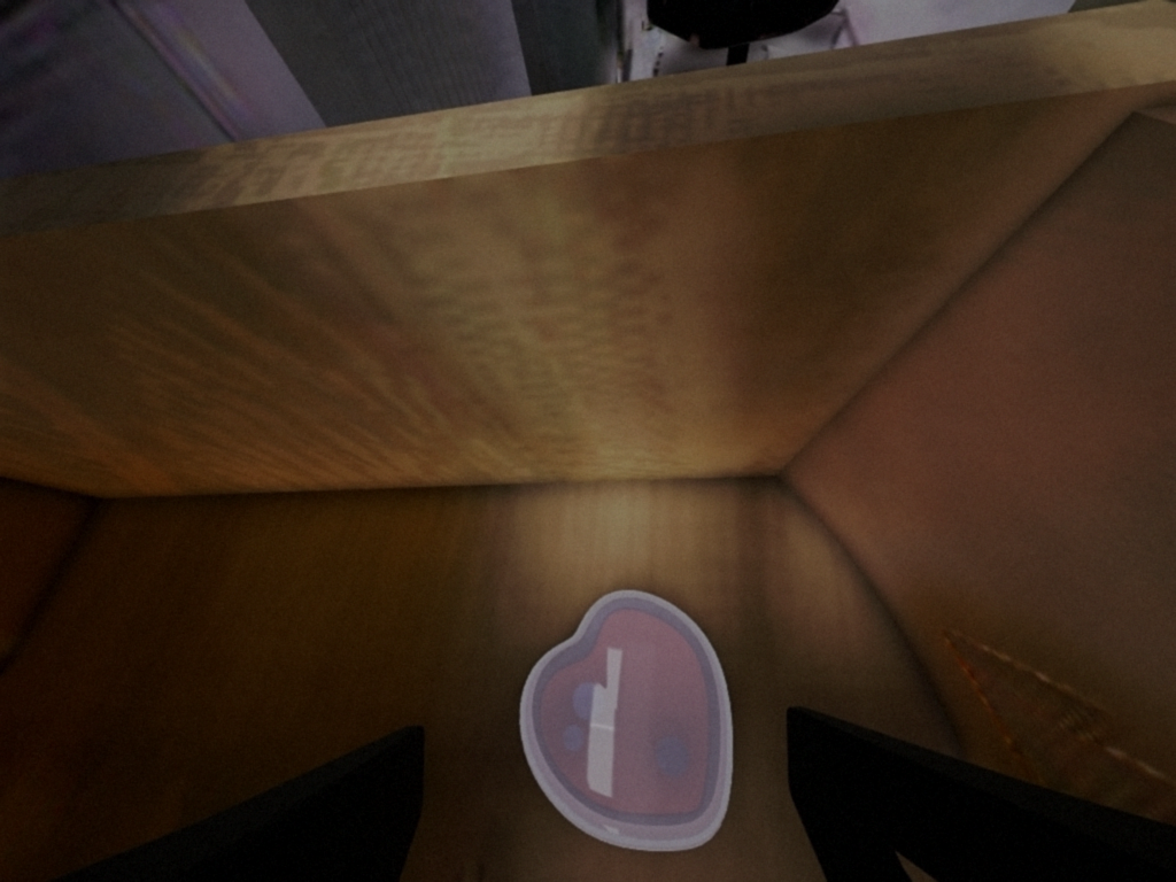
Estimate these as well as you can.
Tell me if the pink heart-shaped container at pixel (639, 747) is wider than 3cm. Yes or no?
yes
